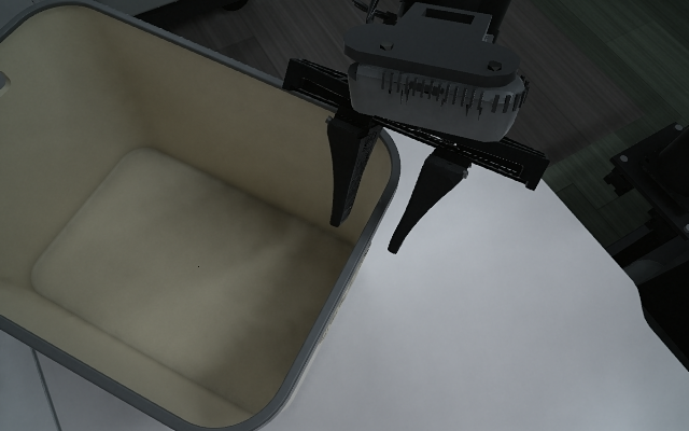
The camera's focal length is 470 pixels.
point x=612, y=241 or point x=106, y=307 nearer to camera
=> point x=106, y=307
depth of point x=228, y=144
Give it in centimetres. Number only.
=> 50
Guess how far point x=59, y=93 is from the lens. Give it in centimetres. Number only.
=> 46
